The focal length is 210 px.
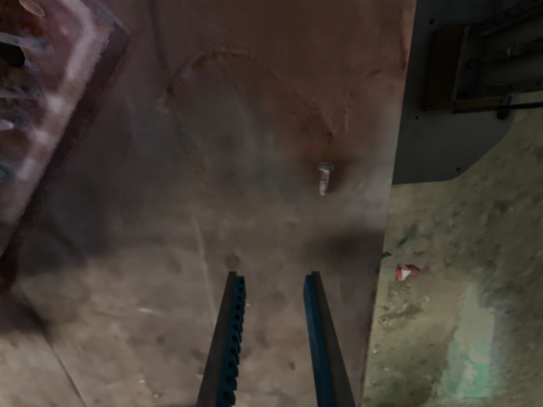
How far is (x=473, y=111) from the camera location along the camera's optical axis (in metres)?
0.431

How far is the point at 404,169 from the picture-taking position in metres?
0.576

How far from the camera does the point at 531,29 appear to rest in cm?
36.4

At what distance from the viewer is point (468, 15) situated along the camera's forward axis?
46.8 centimetres

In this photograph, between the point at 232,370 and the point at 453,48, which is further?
the point at 453,48

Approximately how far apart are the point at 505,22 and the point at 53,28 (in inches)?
24.90

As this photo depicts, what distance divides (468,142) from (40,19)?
772 millimetres

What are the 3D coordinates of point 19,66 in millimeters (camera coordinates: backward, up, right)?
(-78, 50, -92)

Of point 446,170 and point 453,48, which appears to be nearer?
point 453,48

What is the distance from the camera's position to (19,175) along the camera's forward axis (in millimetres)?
94

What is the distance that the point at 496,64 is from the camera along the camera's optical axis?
42.1cm

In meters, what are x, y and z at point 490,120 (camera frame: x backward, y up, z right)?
(-0.543, 0.209, 0.555)

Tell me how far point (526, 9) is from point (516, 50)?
5.5 cm

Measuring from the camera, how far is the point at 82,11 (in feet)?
0.239

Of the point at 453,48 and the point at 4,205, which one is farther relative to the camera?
the point at 453,48

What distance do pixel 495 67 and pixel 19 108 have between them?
0.680m

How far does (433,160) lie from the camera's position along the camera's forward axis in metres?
0.571
